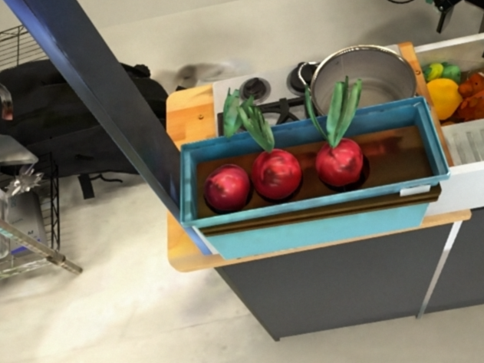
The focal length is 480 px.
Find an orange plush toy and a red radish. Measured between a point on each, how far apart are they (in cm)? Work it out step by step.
Orange plush toy: at (482, 80), depth ~ 71.1 cm
Red radish: at (338, 172), depth ~ 47.6 cm
Offset in the image plane ~ 28.4 cm
Depth offset = 71.1 - 47.6 = 23.5 cm
Distance = sqrt(offset in the image plane**2 + depth offset**2) = sqrt(28.4**2 + 23.5**2) = 36.9 cm
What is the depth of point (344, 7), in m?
1.586
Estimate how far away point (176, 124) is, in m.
0.743
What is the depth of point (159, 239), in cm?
131.4
